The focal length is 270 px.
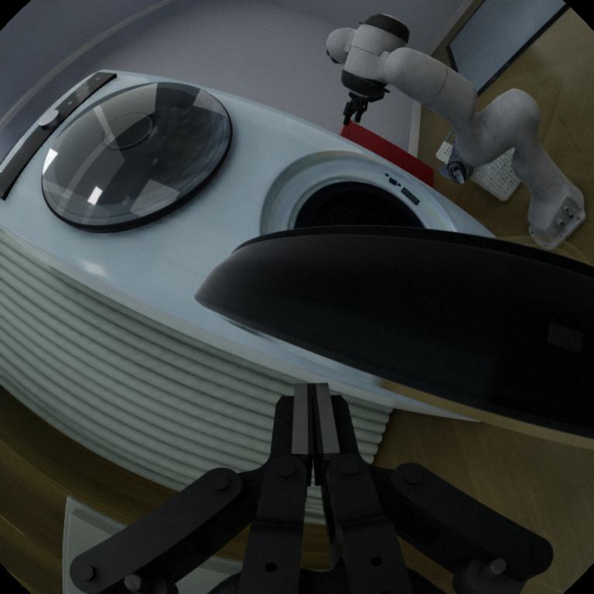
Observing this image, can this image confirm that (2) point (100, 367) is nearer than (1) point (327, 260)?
No

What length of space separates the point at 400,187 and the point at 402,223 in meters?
0.100

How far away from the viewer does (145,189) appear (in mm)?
416

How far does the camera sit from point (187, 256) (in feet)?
1.459

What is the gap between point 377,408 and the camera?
3.067 feet

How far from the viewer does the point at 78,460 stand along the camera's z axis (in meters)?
0.541

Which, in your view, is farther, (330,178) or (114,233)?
(330,178)

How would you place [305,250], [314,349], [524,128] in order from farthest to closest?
[524,128] → [305,250] → [314,349]

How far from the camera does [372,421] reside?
0.931 meters

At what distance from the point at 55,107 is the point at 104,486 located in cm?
107.4

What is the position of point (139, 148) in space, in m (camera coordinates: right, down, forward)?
(-0.307, -0.290, 0.420)

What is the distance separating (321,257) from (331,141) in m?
0.656

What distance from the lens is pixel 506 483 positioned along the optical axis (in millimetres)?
403

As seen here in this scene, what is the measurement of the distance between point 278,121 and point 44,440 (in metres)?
1.144

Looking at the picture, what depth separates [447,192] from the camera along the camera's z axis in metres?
1.182

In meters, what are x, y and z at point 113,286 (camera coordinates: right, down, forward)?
(-0.327, -0.019, 0.414)

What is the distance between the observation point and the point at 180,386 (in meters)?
0.799
